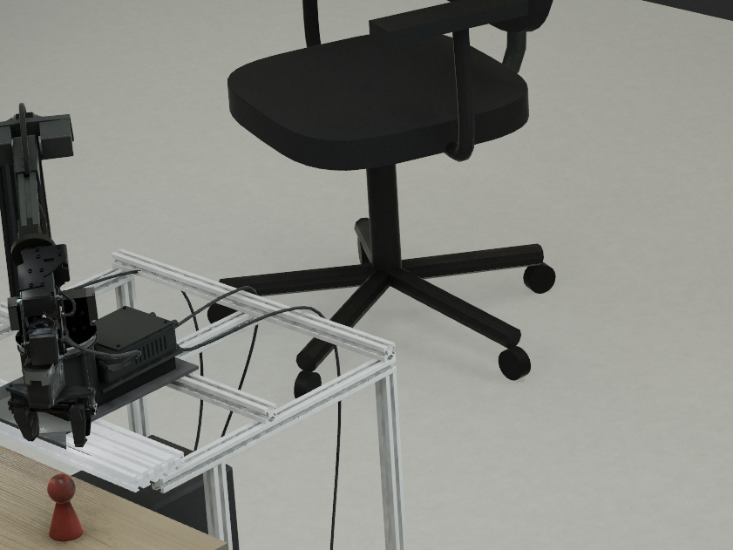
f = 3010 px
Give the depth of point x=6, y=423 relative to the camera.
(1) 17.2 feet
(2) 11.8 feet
2
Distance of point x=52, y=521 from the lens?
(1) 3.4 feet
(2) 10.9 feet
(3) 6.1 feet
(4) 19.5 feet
2
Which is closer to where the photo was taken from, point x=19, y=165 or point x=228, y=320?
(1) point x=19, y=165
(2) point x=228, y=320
1
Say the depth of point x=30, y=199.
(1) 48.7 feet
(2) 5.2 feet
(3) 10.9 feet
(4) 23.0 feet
3
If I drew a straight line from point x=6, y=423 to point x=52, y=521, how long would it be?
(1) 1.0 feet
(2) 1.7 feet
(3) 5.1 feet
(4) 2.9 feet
1
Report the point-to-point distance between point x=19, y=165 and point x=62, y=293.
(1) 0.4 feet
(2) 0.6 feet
2
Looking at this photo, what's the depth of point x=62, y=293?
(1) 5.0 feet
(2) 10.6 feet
2
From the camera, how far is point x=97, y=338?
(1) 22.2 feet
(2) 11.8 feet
2
